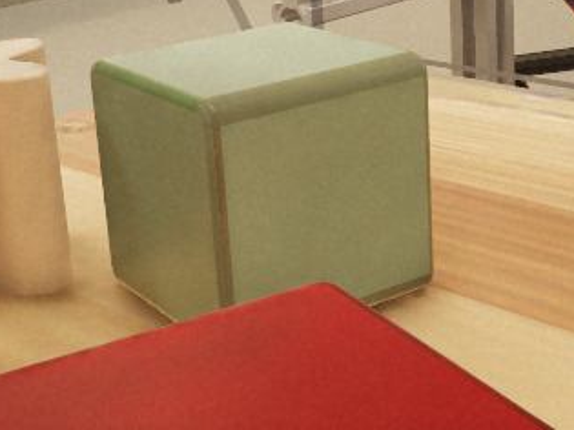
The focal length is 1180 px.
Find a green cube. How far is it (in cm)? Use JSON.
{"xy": [257, 199], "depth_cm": 12.3}
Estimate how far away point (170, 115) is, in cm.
12.5
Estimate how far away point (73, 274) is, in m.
0.152
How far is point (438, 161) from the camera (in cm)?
18.5
